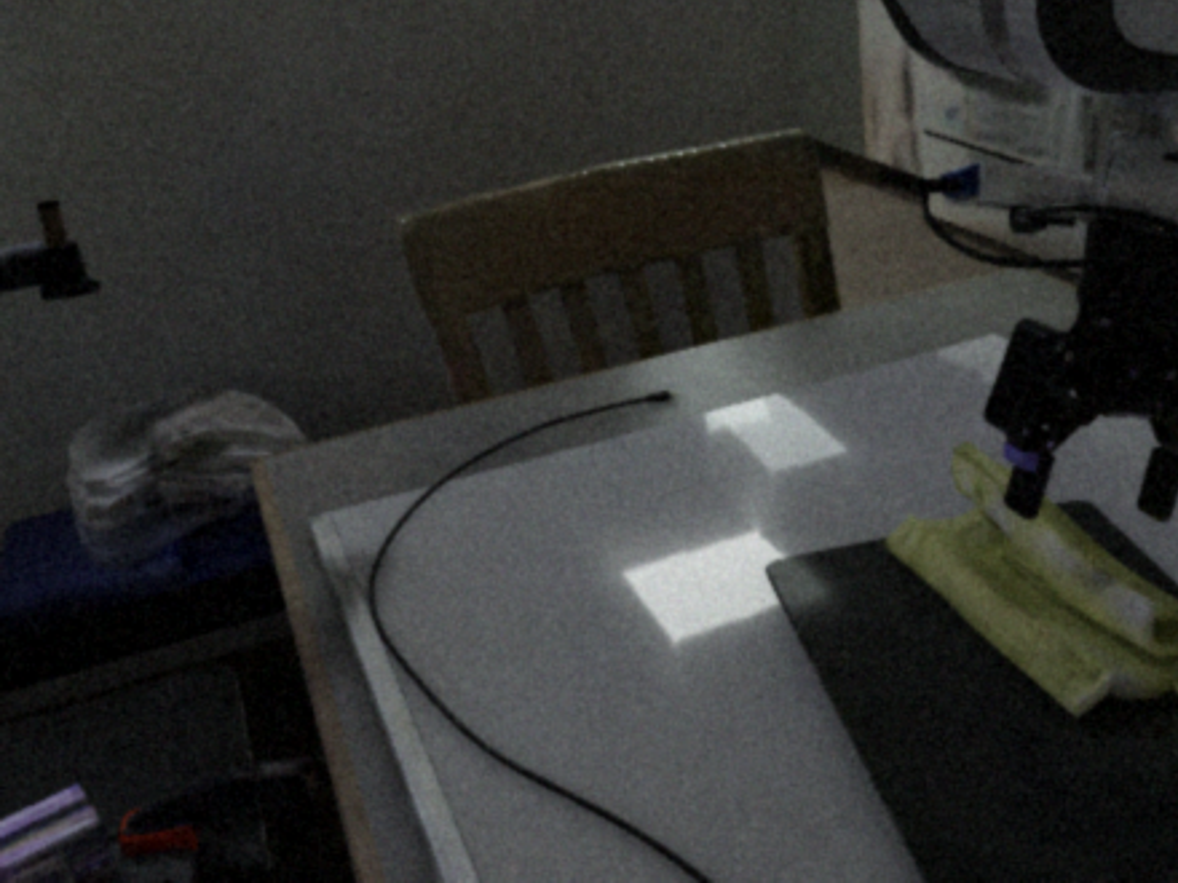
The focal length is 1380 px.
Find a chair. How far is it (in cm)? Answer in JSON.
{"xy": [697, 183], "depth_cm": 136.8}
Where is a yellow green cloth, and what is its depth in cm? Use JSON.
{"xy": [1018, 600], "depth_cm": 76.7}
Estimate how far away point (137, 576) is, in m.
1.605
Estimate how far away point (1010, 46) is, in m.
0.642
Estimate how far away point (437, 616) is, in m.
0.862
